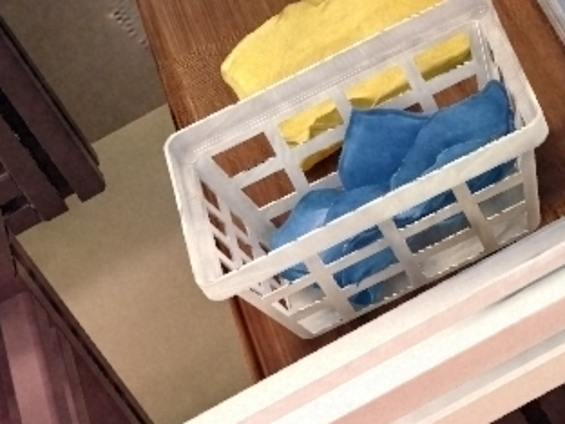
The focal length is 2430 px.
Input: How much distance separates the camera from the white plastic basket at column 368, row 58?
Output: 992mm
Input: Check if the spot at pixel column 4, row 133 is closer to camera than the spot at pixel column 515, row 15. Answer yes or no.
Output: no
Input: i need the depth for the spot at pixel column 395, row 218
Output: 936mm
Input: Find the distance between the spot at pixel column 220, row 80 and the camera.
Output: 1131mm
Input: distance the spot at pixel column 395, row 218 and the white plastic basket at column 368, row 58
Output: 86mm
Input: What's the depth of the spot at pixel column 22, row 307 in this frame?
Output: 1015mm
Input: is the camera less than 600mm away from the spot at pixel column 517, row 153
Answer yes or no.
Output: no
